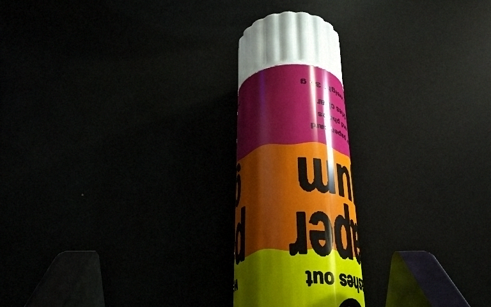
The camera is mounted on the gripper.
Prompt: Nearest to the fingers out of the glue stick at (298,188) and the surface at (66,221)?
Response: glue stick at (298,188)

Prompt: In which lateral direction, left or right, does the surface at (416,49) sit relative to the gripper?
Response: right

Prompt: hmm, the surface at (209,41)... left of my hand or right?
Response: left

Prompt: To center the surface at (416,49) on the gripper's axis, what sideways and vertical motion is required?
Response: right by 5.8 cm; up by 3.9 cm

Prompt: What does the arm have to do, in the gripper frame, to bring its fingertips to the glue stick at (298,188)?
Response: right by 1.1 cm; up by 1.7 cm; forward by 1.0 cm

